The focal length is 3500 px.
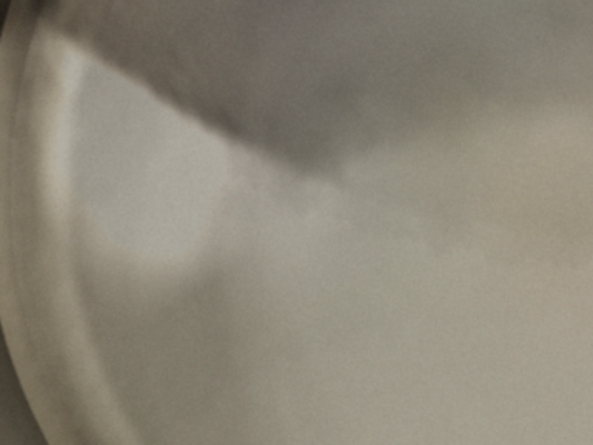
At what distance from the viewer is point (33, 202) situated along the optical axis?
1.626ft

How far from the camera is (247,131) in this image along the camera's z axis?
49.3cm

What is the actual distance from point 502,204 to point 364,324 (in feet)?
0.083

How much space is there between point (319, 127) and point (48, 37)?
0.043m

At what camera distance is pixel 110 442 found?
19.00 inches

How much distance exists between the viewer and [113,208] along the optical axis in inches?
19.46

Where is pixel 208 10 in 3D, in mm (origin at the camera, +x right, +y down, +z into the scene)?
(-13, -30, 500)

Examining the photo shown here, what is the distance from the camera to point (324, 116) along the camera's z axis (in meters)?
0.491

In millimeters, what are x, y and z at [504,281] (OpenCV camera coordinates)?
(28, 8, 477)

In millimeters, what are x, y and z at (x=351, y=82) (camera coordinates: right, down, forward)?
(8, -20, 491)

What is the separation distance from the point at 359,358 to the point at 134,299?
3.4cm

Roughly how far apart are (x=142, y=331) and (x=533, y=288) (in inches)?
2.18

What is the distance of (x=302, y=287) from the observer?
0.484 meters

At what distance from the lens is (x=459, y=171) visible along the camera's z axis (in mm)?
483

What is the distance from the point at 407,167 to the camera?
19.10 inches

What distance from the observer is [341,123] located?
0.490 m
